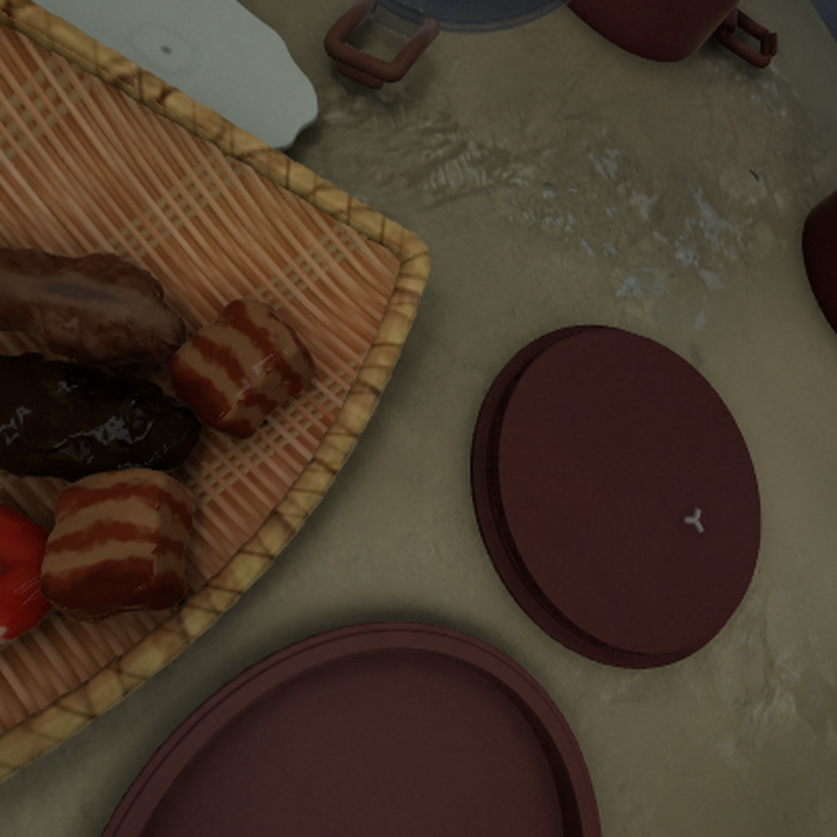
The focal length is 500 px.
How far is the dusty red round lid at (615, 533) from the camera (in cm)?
20.1
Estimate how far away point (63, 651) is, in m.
0.114
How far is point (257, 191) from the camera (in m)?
0.144
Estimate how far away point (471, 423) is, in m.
0.189
